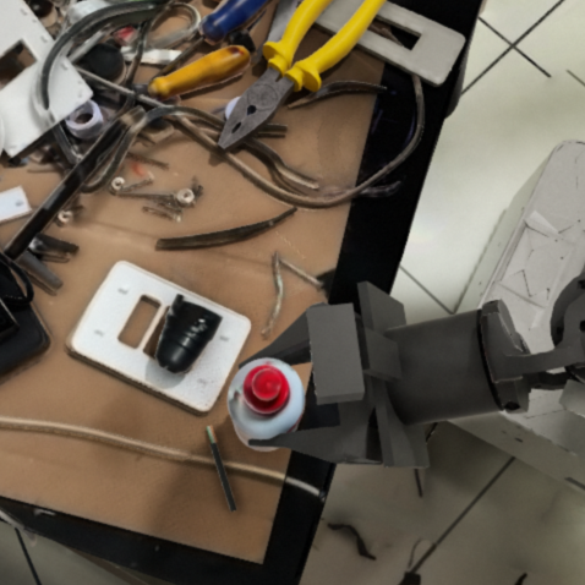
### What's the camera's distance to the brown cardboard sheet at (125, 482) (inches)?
Somewhere near 20.6 inches.

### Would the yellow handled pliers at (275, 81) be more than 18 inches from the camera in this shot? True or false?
True.

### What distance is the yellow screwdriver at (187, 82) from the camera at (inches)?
Somewhere near 23.9 inches.

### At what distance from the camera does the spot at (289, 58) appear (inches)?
Its depth is about 24.0 inches.

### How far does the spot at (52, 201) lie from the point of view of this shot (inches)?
22.4 inches or so.

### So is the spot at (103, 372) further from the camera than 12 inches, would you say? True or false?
True.

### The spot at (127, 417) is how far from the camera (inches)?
That's 21.2 inches.

